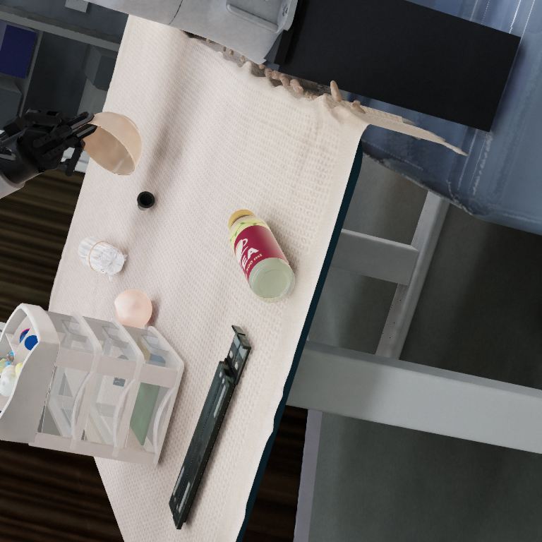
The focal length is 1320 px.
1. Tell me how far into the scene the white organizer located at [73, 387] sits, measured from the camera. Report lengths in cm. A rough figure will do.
approximately 184 cm
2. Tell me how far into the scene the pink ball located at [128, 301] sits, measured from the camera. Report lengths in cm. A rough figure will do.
approximately 205 cm
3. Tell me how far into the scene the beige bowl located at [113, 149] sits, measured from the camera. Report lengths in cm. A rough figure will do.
approximately 220 cm
